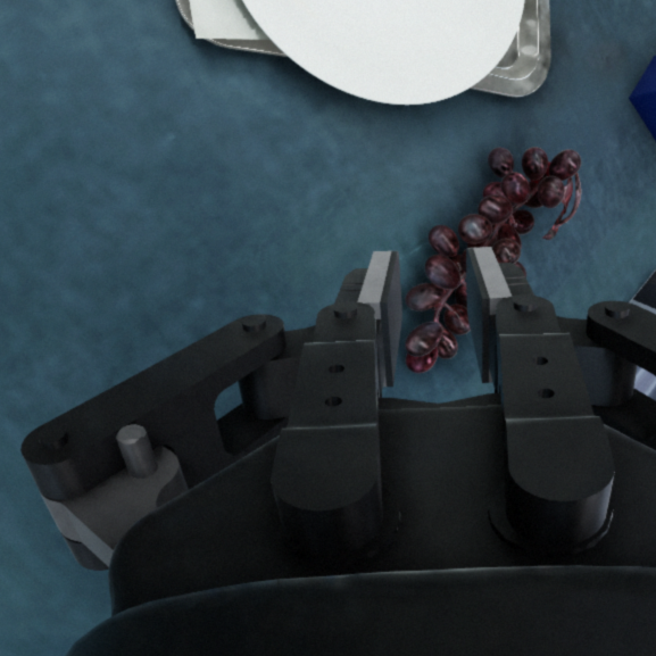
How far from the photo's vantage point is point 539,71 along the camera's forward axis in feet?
1.10

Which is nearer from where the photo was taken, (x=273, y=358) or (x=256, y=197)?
(x=273, y=358)

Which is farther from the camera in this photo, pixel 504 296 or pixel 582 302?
pixel 582 302

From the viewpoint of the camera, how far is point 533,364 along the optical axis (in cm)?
8.2

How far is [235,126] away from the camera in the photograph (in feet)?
0.95

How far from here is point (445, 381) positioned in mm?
363

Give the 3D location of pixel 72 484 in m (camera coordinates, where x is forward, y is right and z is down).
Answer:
(0.080, -0.040, 0.026)

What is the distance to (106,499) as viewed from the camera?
82 mm

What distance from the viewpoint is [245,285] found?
30.7 centimetres

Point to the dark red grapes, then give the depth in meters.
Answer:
(486, 221), 0.311 meters

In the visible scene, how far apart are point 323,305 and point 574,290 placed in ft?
0.65

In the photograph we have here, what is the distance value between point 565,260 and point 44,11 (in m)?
0.38

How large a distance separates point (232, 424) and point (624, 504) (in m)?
0.08

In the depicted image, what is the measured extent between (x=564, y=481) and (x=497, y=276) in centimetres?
8.0

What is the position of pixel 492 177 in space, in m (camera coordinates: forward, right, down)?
(0.352, 0.109, -0.098)

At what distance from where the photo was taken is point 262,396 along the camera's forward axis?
0.381 ft

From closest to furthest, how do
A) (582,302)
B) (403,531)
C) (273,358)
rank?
(403,531) < (273,358) < (582,302)

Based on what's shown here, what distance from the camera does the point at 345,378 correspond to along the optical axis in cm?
8.6
